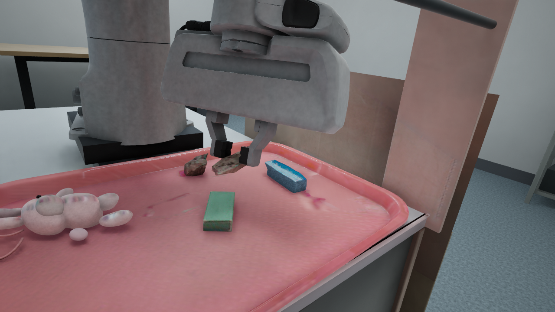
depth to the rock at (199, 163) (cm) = 41.2
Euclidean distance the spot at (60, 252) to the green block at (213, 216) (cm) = 13.1
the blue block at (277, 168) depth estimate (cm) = 42.1
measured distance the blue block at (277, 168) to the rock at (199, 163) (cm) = 10.8
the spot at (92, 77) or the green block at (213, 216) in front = green block at (213, 216)
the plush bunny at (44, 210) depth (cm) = 26.0
